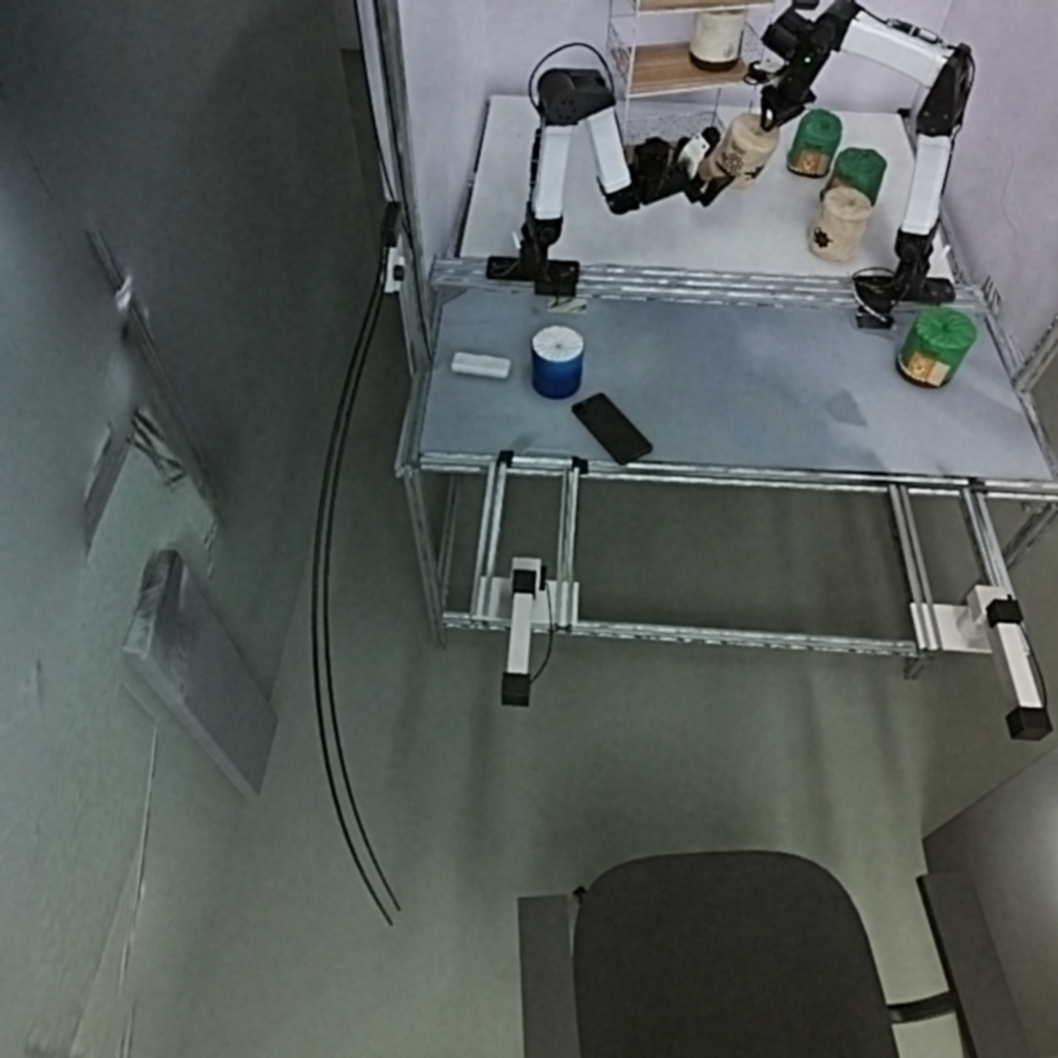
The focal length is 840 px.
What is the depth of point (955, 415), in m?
1.63
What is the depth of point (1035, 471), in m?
1.55
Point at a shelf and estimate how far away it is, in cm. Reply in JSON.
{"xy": [634, 64], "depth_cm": 190.7}
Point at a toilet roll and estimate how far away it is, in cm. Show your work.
Position in the image: (550, 361)
Edge pixels: (557, 326), (557, 399)
Size in pixels = 399 - 326 = 73 px
Physical size ≈ 13.7 cm
Distance from the camera = focal length * physical size / size in pixels = 840 * 13.7 / 73 = 157.6 cm
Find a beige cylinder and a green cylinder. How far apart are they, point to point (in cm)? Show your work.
Beige cylinder: pixel (744, 160), depth ≈ 174.7 cm
Green cylinder: pixel (938, 346), depth ≈ 158.3 cm
Offset in the image plane ≈ 53.2 cm
Depth offset = 174.7 - 158.3 = 16.4 cm
Distance = sqrt(offset in the image plane^2 + depth offset^2) = sqrt(53.2^2 + 16.4^2) = 55.7 cm
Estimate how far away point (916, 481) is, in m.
1.53
